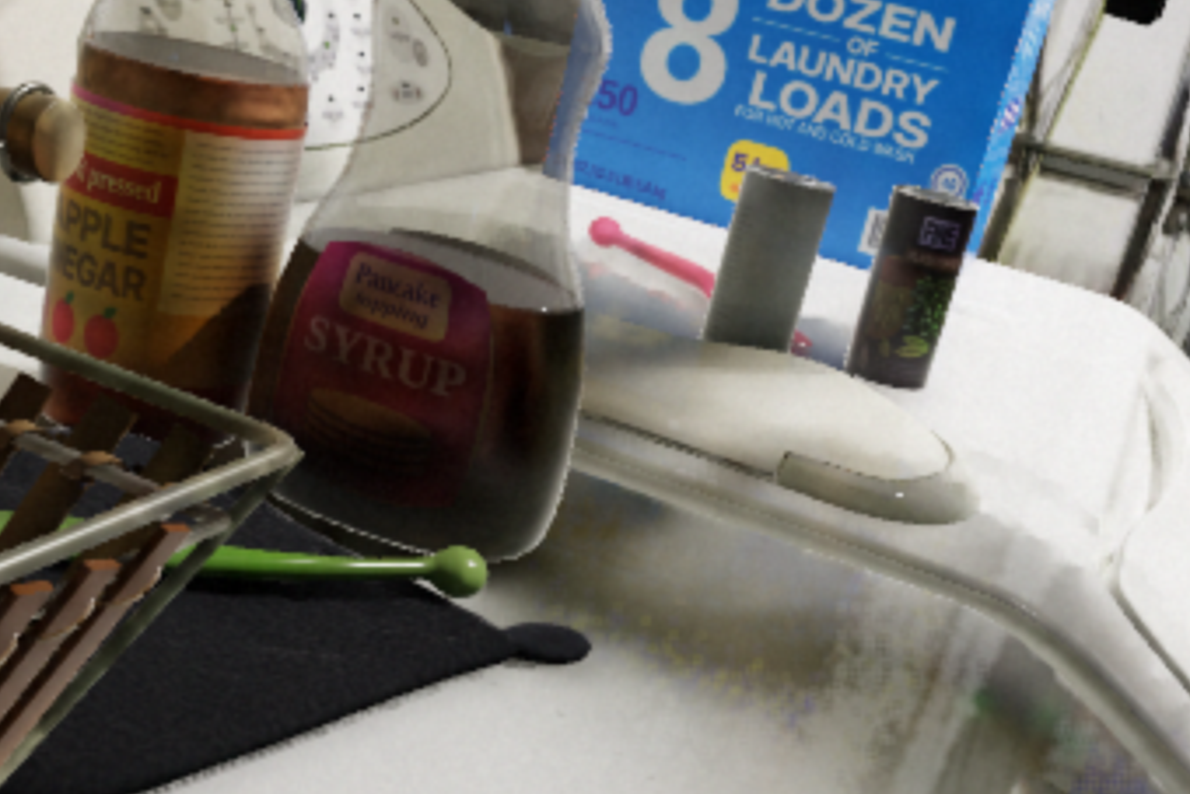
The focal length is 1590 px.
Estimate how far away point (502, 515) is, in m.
0.450
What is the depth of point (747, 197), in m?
0.697
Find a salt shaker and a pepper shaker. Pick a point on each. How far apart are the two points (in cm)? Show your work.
Salt shaker: at (771, 211), depth ≈ 68.9 cm
Pepper shaker: at (876, 344), depth ≈ 75.1 cm
Difference across the image ≈ 8.0 cm
Depth difference = 75.1 − 68.9 = 6.2 cm
Distance = √(difference across the image² + depth difference²) = √(8.0² + 6.2²) = 10.1 cm
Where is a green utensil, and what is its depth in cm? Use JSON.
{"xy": [446, 568], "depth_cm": 41.4}
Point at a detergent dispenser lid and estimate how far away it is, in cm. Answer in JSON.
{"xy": [768, 397], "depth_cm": 63.7}
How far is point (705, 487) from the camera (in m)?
0.560
